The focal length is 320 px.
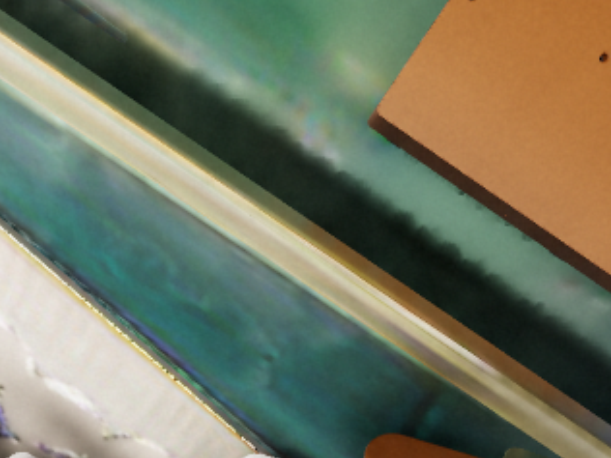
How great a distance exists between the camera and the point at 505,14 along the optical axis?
1.469 feet

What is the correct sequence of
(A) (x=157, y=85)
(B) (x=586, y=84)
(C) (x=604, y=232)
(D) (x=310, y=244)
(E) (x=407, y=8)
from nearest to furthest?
(D) (x=310, y=244) < (B) (x=586, y=84) < (C) (x=604, y=232) < (E) (x=407, y=8) < (A) (x=157, y=85)

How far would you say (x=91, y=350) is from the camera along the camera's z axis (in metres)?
0.092

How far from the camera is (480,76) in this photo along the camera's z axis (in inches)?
18.18

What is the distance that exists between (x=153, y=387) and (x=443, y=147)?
0.482m

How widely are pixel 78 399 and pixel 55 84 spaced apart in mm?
98

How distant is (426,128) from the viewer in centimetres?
47.8

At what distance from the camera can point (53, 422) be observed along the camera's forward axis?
0.099m

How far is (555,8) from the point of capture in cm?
44.3

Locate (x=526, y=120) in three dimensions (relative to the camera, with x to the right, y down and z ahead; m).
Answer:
(0.285, -0.136, 0.467)

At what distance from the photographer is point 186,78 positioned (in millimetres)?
786

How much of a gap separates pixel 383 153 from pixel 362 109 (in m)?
0.110

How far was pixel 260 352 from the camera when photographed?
3.58 inches

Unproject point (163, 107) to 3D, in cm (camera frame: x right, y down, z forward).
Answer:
(-36.5, -29.6, 80.2)

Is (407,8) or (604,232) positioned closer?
(604,232)

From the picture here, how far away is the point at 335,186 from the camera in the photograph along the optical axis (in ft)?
2.640

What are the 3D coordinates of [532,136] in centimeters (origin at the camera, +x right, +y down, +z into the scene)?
(29.6, -11.6, 47.0)

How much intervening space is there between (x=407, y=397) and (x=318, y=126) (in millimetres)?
748

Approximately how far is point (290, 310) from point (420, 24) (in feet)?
2.663

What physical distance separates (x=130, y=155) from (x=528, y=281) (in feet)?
3.087

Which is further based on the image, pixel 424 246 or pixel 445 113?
pixel 424 246

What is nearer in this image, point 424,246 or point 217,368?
point 217,368

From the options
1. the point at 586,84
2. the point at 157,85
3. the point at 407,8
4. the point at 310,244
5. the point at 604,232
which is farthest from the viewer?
the point at 157,85
